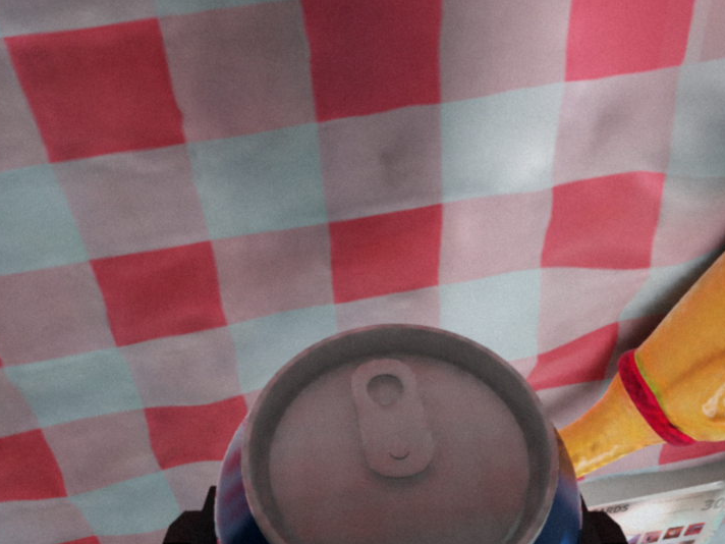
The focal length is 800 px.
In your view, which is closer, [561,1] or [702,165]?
[561,1]

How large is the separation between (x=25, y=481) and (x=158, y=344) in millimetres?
100

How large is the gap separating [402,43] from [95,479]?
0.224 meters

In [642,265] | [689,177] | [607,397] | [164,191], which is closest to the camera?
[164,191]

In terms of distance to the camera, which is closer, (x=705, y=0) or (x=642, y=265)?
(x=705, y=0)

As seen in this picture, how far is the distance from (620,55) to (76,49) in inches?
6.43

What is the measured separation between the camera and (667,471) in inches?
16.69

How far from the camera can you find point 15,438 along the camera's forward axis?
12.54 inches

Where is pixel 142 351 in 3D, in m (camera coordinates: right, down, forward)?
(-0.081, 0.029, 0.296)

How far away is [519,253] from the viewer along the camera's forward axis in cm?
30.1

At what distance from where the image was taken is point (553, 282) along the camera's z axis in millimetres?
308

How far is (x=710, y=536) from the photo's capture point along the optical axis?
1.519ft

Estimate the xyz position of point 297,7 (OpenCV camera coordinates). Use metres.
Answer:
(-0.018, -0.074, 0.221)

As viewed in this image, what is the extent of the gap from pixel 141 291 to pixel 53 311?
1.21 inches

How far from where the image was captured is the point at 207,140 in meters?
0.244

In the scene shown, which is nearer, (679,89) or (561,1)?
(561,1)

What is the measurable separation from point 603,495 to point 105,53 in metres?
0.330

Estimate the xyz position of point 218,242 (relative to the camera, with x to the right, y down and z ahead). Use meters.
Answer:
(-0.049, -0.010, 0.273)

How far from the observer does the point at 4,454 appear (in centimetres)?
32.2

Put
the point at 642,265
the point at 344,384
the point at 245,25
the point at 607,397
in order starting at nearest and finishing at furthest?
the point at 344,384, the point at 245,25, the point at 642,265, the point at 607,397

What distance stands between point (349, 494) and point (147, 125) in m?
0.149

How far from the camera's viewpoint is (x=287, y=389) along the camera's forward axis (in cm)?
14.6

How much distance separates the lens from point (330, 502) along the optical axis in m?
0.129
